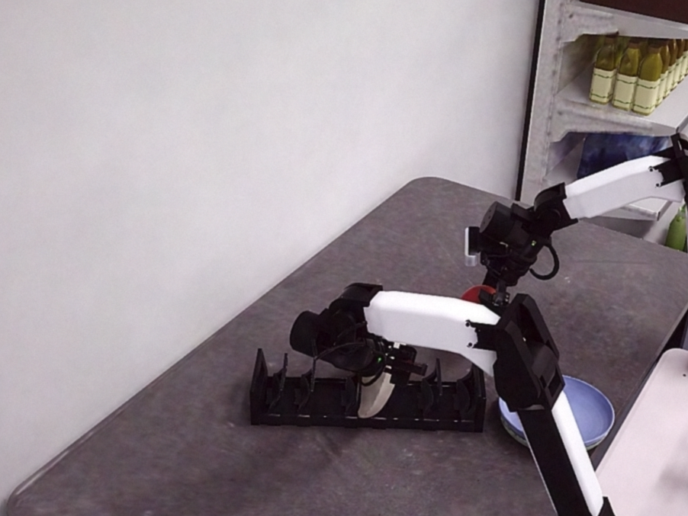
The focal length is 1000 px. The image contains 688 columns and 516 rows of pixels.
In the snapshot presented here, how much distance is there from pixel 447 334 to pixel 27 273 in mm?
638

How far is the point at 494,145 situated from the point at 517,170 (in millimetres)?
261

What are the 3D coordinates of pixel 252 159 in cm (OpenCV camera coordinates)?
(-17.1, -18.4, 188.8)

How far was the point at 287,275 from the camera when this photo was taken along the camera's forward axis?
6.993 ft

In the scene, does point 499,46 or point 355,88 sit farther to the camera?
point 499,46

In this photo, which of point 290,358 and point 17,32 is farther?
point 290,358

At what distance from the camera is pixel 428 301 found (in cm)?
130.1

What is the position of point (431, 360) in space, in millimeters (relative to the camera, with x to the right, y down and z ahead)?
(163, 191, 1863)

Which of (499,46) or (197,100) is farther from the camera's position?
(499,46)

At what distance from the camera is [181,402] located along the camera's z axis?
5.771 ft

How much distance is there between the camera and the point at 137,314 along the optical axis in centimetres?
173.9

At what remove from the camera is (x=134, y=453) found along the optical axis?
65.14 inches

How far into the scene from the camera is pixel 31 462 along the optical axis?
1.624 meters

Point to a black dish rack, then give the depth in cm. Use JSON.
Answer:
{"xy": [300, 396], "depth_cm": 175.4}

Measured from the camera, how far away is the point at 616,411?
174.9 centimetres

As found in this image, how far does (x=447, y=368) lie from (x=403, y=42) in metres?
0.797

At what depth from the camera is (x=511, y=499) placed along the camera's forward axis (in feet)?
5.162

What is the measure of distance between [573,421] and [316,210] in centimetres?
98.0
